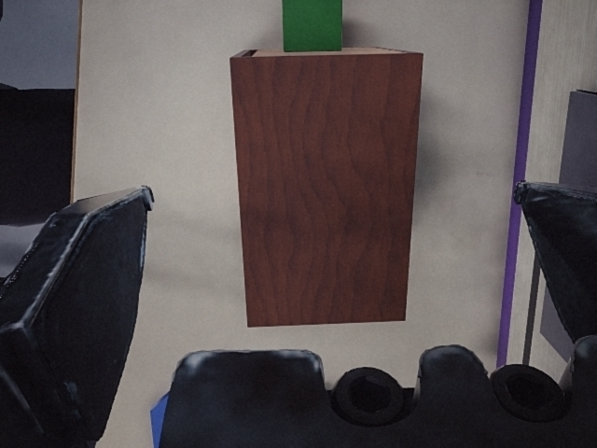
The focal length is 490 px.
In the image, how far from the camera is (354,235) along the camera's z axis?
16.2cm

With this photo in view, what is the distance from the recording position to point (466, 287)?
0.249 meters

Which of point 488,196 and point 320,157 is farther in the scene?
point 488,196

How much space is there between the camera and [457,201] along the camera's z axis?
232 millimetres

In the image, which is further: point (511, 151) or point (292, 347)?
point (292, 347)

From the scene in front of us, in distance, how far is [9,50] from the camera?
910mm

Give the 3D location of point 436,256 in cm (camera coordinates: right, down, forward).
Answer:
(6.7, 1.6, 24.2)

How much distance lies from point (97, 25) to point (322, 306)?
0.467ft

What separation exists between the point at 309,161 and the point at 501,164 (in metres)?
0.116

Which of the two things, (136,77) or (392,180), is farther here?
(136,77)

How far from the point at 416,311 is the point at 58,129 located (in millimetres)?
264

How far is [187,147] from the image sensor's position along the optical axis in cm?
21.7

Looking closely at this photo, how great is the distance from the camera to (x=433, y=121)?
0.218m

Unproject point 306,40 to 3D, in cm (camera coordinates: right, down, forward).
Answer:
(0.3, -6.2, 16.8)

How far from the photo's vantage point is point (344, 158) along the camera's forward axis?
0.501 feet

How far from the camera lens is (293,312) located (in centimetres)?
17.2
